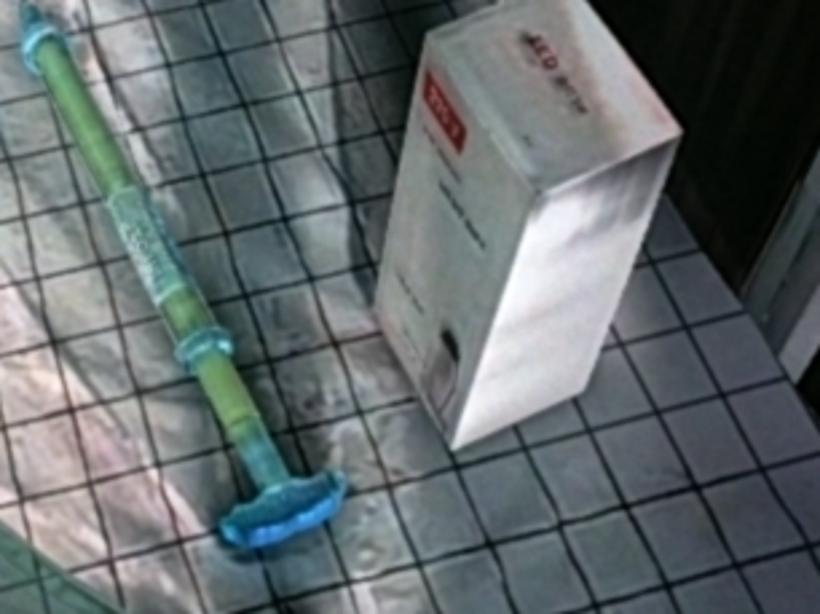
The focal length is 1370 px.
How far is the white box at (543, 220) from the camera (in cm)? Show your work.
Real size: about 12.3 cm
Opposite edges: (394, 190), (642, 240)
Size in pixels = sqrt((642 - 394)^2 + (240 - 190)^2) = 253 px
Depth = focal length * real size / size in pixels = 1370 * 12.3 / 253 = 66.6 cm
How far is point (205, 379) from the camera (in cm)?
74.3
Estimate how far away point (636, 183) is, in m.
0.582
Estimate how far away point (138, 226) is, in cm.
78.5
